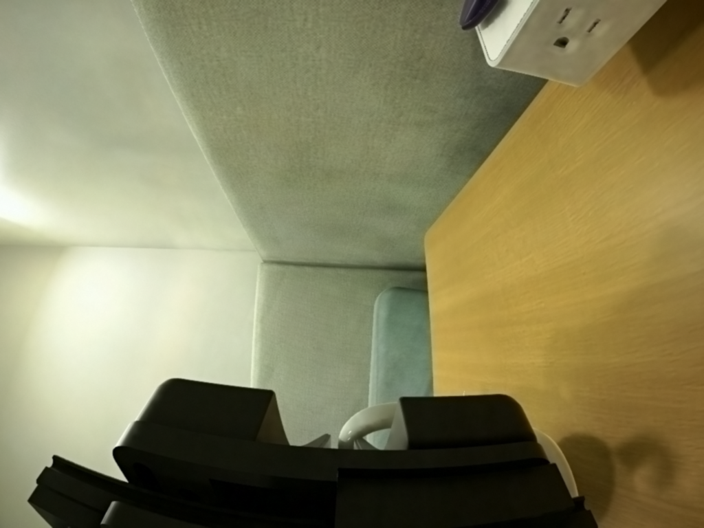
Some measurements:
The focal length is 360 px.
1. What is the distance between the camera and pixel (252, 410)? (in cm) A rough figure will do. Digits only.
5
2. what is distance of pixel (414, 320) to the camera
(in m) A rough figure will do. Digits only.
0.94
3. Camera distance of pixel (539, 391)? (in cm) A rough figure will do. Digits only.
20
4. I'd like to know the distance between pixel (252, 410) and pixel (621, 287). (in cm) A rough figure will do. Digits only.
17
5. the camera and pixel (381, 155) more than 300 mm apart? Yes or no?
Yes
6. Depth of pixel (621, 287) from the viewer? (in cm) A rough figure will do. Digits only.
14
